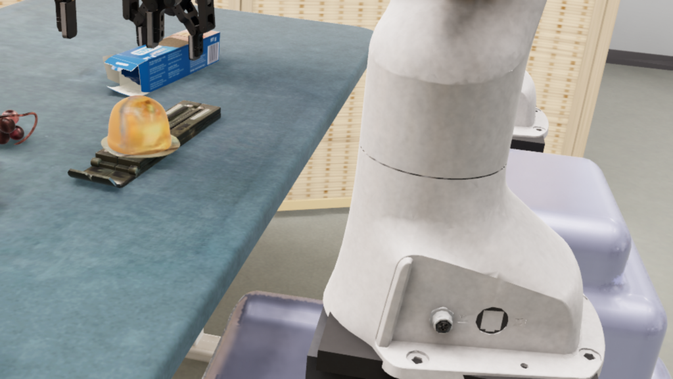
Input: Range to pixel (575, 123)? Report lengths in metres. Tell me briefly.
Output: The camera sees pixel (575, 123) at a depth of 2.203 m.
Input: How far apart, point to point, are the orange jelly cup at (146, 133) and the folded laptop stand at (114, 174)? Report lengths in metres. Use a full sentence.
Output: The direct distance between the orange jelly cup at (146, 133) and the folded laptop stand at (114, 174) works out to 0.056 m.
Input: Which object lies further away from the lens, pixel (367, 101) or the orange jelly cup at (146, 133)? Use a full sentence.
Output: Between pixel (367, 101) and the orange jelly cup at (146, 133), the greater distance from the camera belongs to the orange jelly cup at (146, 133).
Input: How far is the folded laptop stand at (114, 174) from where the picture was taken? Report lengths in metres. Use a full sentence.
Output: Relative to the camera, the folded laptop stand at (114, 174) sits at a depth of 0.828 m.
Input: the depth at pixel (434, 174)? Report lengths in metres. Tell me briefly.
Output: Looking through the camera, pixel (434, 174) is about 0.520 m away.
